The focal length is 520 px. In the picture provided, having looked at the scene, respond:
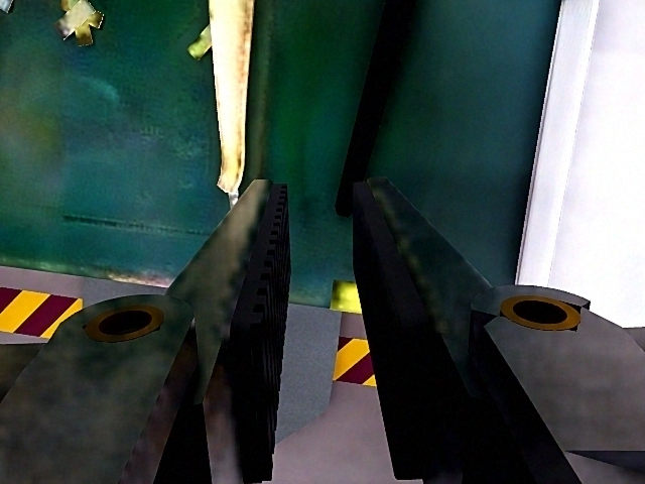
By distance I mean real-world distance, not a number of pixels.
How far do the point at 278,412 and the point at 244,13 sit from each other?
946 mm

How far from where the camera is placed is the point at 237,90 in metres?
0.184

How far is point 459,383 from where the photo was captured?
42 mm

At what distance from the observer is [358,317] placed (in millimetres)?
1005

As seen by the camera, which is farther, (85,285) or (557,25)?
(85,285)

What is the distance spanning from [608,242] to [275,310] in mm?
167

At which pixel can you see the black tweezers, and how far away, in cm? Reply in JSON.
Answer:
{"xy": [393, 31], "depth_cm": 17.7}

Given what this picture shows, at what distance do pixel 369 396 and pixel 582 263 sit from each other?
0.904m

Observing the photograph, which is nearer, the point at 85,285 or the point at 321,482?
the point at 85,285

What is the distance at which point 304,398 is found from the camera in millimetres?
1013

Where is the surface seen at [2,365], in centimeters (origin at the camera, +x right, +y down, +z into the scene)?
(-2.7, 1.0, 4.4)

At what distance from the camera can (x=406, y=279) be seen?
0.201ft

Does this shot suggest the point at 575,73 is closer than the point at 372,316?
No

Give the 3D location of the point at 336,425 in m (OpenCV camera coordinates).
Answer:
(0.028, 0.377, 1.070)

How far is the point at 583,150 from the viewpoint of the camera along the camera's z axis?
0.186 metres

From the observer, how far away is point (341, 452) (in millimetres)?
1087

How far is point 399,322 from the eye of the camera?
5.2 centimetres

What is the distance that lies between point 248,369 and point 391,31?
6.05 inches
